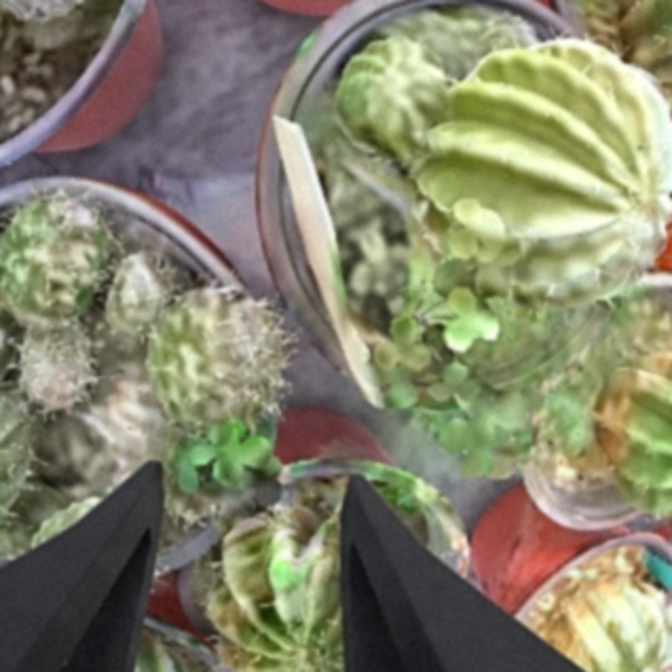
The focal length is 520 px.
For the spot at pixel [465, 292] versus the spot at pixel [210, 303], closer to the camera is the spot at pixel [465, 292].
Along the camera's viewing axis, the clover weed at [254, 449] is 10 cm out.
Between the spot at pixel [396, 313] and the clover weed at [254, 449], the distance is 6 cm.
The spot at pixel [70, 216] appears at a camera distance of 10 cm.
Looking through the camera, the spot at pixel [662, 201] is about 9 cm away.
